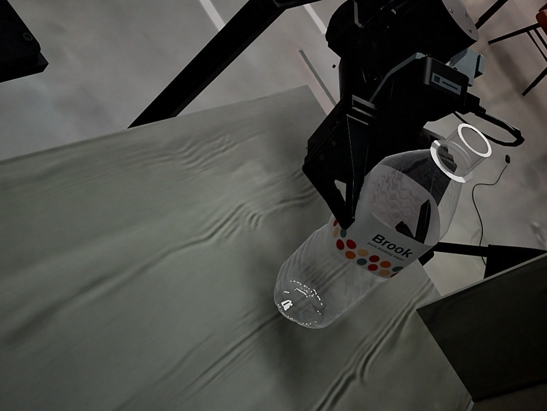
**Would the clear water bottle @ (397, 185) be more than 20 centimeters from the camera in this shot?**
Yep

**Based on this photo, what's the distance between the spot at (429, 347) and the clear water bottle @ (397, 185)? Round it.**
Around 38 centimeters

**The spot at (123, 30) or the spot at (237, 111), farther from camera?**
The spot at (123, 30)

**What's the range from the camera to the spot at (185, 312)? Round it.**
Around 47 centimeters

